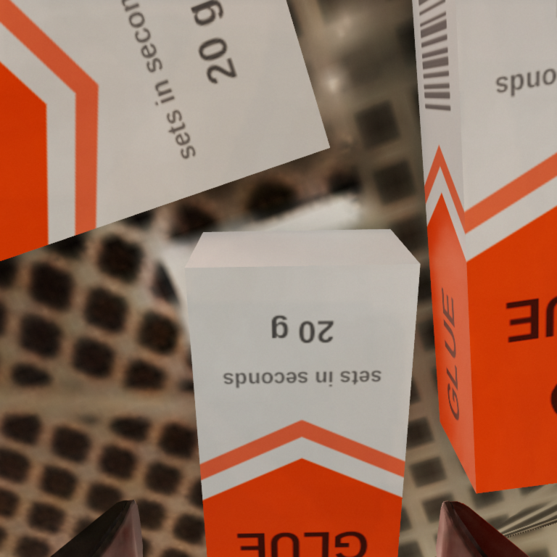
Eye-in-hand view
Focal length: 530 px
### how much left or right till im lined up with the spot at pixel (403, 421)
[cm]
Right 2.1 cm

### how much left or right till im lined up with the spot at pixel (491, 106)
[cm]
Right 2.9 cm

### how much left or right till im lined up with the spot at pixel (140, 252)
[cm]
Left 3.0 cm

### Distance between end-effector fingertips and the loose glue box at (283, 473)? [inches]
0.4 in

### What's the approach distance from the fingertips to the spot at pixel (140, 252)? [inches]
1.2 in

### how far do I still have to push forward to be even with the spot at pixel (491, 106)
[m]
0.008 m

